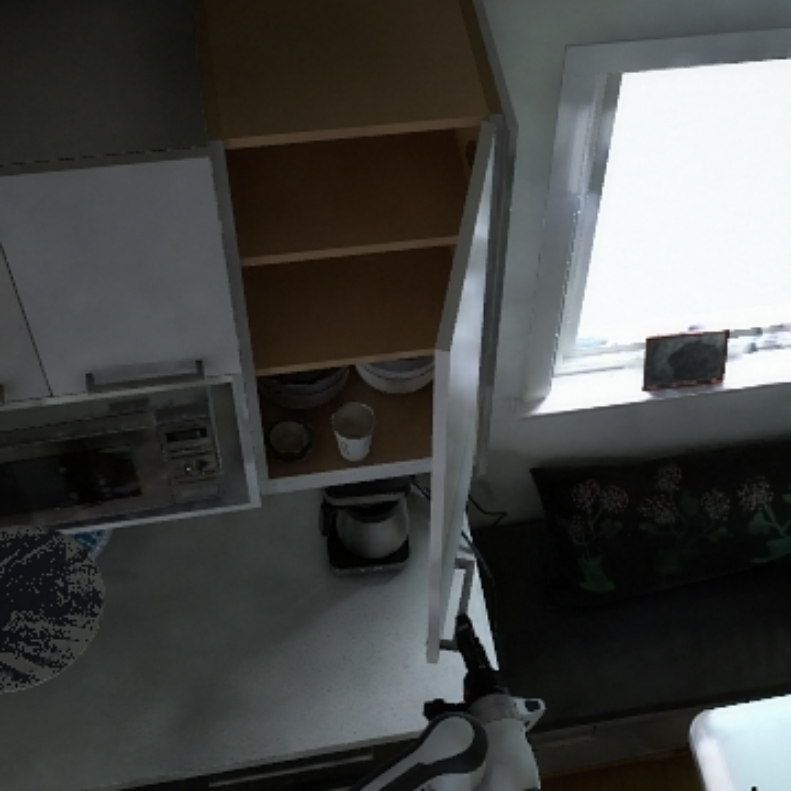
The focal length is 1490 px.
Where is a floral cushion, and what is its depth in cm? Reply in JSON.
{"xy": [680, 532], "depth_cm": 354.4}
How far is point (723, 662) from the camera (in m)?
3.56
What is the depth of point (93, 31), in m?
2.05
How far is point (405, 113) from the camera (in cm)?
201.5
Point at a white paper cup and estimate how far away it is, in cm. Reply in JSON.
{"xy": [361, 427], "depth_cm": 270.7}
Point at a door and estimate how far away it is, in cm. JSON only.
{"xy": [157, 249], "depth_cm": 206.5}
